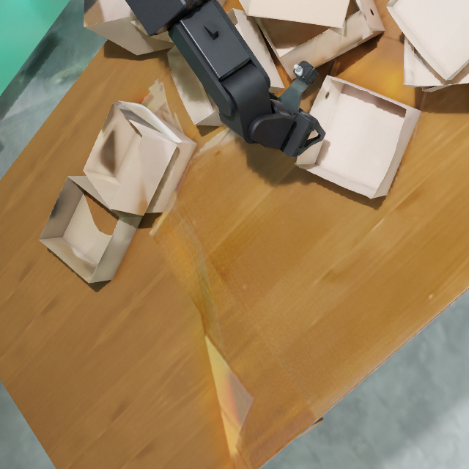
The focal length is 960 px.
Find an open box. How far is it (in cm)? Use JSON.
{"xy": [86, 255], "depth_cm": 193.2}
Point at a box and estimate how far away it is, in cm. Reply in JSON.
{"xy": [141, 149], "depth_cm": 167.5}
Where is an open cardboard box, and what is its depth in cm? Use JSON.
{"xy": [371, 159], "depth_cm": 159.2}
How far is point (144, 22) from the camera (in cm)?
135.9
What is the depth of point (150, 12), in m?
1.349
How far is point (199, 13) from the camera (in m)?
1.368
